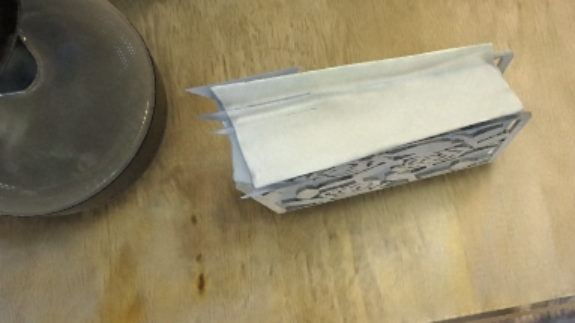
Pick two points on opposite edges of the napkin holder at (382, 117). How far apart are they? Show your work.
Actual size ≈ 14.1 cm
Opposite edges: (232, 148), (511, 91)
Apparent size = √((511 − 232)² + (148 − 91)²) = 285 px
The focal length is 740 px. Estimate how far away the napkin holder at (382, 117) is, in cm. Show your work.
Distance = focal length × actual size / apparent size = 740 × 14.1 / 285 = 36.6 cm
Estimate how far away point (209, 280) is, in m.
0.52
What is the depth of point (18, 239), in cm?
52.9
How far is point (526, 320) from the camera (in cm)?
51.2
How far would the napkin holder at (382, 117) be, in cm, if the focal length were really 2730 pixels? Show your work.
Distance = focal length × actual size / apparent size = 2730 × 14.1 / 285 = 135.1 cm
